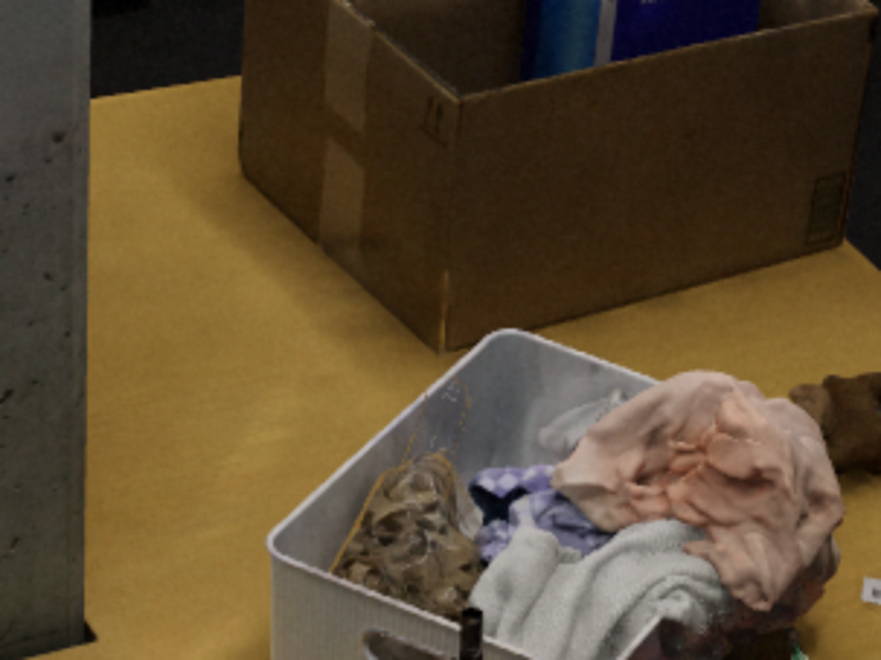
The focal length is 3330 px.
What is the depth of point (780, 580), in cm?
252.0
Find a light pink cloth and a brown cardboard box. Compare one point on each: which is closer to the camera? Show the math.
Light pink cloth: pixel (644, 475), depth: about 256.9 cm
Brown cardboard box: pixel (350, 129), depth: about 301.1 cm
Depths: 256.9 < 301.1
Closer: light pink cloth
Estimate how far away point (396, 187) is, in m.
2.975
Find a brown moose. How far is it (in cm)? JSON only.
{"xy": [859, 414], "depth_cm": 292.0}
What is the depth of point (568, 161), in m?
2.968
